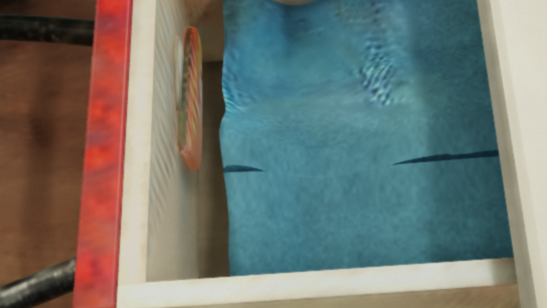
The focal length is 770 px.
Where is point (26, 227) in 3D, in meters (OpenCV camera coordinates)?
(-0.083, 0.025, 0.259)

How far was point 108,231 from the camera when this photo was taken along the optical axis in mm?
165

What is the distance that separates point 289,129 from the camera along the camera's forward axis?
22.0cm

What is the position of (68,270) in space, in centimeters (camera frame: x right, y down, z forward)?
(-5.3, 3.0, 20.3)

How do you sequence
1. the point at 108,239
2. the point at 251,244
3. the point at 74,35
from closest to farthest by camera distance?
the point at 108,239
the point at 251,244
the point at 74,35

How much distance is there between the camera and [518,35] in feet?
0.53

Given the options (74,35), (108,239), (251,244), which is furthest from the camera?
(74,35)

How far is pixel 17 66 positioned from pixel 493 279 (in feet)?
0.66

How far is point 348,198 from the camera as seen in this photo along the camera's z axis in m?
0.21

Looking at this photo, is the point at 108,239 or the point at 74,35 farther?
the point at 74,35

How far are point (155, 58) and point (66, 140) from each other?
10.0 cm

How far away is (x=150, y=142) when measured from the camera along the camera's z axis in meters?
0.17

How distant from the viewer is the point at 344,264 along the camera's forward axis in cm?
20.4

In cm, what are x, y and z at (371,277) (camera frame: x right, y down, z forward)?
(2.0, 2.5, 15.8)

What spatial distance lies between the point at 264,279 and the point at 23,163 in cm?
14.1

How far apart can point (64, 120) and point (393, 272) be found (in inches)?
6.23

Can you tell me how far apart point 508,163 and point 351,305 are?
4.4cm

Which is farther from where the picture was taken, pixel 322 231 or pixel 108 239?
pixel 322 231

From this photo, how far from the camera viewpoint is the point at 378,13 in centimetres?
22.9

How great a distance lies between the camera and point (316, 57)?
0.23 m

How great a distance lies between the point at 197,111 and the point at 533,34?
0.11 m

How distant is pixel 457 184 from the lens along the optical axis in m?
0.20
